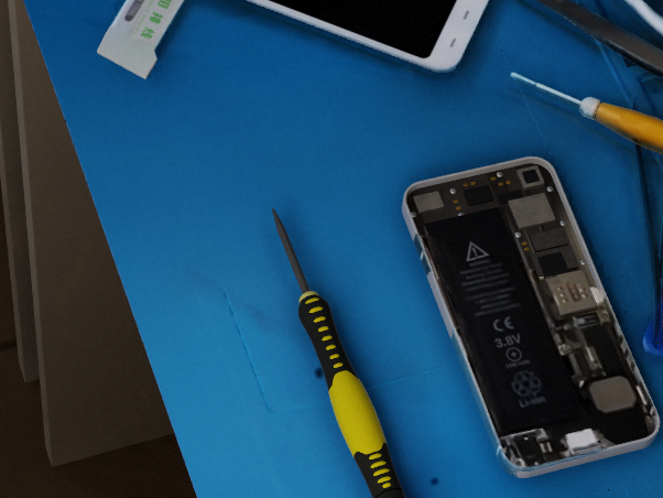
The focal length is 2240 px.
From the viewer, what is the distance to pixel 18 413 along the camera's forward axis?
1.625m

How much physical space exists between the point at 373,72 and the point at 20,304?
712 mm

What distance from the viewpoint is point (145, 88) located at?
863mm

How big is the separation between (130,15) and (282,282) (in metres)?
0.132

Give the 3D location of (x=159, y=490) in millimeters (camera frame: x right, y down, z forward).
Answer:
(-123, 173, 1601)

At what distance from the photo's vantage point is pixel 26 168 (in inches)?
50.22

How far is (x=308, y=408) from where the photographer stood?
796 millimetres

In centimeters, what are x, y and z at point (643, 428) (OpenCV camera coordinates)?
(11.0, 6.3, 79.5)

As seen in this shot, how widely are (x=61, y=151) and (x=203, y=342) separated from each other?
0.482 m

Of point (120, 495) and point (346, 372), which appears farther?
point (120, 495)

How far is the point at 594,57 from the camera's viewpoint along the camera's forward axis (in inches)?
34.89

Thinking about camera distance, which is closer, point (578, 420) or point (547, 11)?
point (578, 420)

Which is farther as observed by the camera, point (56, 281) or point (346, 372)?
point (56, 281)

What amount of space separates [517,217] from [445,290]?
0.042 m

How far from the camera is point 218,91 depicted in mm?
865

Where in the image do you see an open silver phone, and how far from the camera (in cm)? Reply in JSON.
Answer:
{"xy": [569, 379], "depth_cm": 80.4}

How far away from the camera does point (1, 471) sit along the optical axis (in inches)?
62.99

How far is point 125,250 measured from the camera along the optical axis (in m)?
0.825

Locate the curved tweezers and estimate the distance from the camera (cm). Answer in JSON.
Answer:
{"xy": [652, 58], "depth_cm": 87.5}
